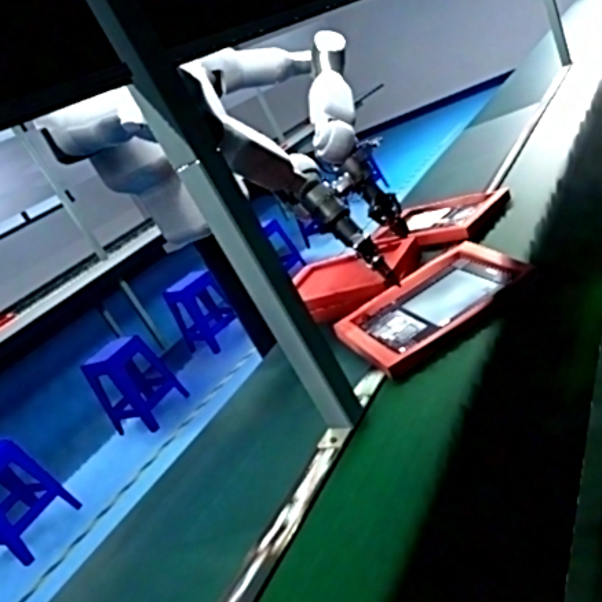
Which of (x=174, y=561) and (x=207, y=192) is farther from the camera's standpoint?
(x=174, y=561)

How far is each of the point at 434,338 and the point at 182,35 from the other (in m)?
0.57

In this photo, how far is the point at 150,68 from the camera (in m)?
0.68

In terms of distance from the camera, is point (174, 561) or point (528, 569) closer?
point (528, 569)

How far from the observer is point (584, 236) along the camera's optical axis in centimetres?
105.6

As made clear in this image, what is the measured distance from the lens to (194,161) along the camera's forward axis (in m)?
0.72

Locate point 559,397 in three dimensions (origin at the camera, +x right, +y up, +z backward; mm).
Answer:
(332, -124, -707)

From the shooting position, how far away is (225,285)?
143.9cm

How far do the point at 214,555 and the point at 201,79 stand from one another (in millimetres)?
1035

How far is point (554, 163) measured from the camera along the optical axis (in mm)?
1501

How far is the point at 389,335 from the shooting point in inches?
39.67

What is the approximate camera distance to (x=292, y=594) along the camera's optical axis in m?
0.65

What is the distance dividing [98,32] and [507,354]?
2.221 ft

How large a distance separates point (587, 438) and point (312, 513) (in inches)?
14.03

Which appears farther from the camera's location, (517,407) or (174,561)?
(174,561)

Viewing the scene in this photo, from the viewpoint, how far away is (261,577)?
2.238 ft

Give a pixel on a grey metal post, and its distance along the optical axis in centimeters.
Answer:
[323,385], 83.3 centimeters

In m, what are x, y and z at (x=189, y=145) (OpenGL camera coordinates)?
(-0.130, 0.184, -0.708)

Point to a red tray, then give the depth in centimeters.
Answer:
(491, 205), 132.9 centimeters
